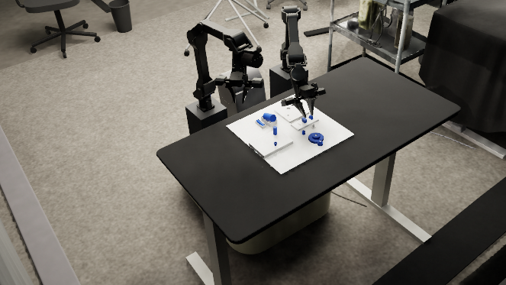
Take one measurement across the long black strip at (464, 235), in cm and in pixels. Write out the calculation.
Actual size ≈ 23.4 cm
Endpoints: (452, 219), (480, 254)
Size in the image = √((480 − 452)² + (254 − 219)²) = 45 px
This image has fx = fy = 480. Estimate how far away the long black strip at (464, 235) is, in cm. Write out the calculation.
Depth = focal length × actual size ÷ size in the image = 480 × 23.4 ÷ 45 = 249.6 cm
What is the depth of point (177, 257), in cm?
253.9
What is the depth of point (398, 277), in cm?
234.7
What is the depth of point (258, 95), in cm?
241.4
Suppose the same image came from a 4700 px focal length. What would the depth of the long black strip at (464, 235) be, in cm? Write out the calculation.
Depth = focal length × actual size ÷ size in the image = 4700 × 23.4 ÷ 45 = 2444.0 cm
